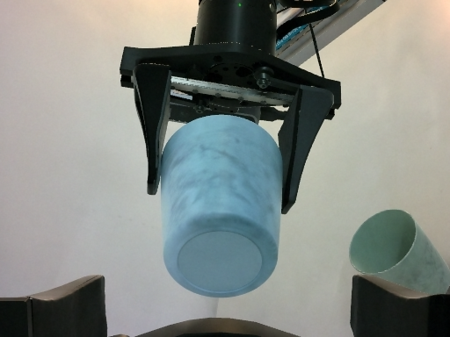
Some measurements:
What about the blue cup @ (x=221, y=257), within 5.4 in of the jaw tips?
Yep
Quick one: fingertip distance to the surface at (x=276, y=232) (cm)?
~6.8 cm
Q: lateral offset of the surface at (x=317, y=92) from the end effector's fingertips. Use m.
Right: 0.055 m
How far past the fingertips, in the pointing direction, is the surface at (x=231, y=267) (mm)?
~59 mm
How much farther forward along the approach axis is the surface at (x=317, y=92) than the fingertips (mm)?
~126 mm
